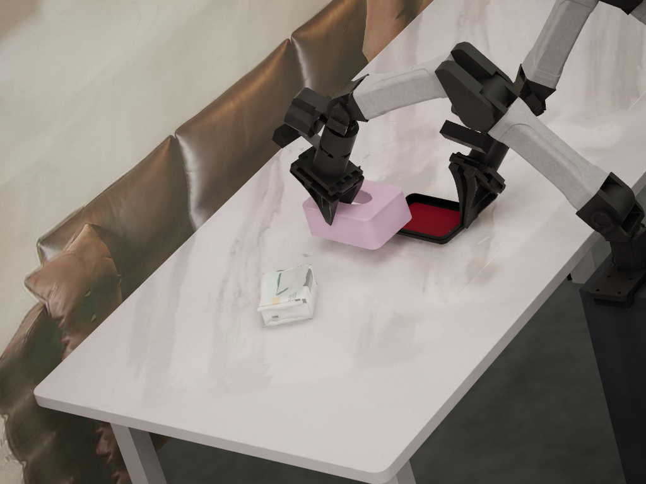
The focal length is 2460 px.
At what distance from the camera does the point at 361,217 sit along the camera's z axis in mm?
4203

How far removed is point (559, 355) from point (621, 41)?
79.4cm

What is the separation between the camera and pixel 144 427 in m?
4.032

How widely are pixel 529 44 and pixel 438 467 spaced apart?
876 millimetres

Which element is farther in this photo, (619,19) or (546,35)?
(619,19)

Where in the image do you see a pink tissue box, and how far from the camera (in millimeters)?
(378, 198), 4237 millimeters

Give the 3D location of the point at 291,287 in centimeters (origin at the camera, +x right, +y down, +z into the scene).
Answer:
(-5.4, 7.7, 416.4)

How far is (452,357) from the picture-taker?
12.937 feet

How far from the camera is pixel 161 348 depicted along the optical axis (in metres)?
4.201

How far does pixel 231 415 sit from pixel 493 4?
140.1 centimetres

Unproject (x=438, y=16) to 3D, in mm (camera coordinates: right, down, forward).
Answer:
(237, -463, 5046)

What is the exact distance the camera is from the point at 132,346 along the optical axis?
423.1 cm

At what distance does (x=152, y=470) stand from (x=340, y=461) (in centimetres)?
59.2

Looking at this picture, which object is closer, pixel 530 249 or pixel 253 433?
pixel 253 433

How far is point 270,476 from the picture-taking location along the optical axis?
16.769 feet

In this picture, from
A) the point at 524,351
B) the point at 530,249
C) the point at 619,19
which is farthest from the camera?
the point at 524,351

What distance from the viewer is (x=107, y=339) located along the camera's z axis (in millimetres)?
4273

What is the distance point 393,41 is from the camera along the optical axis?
5.000 m
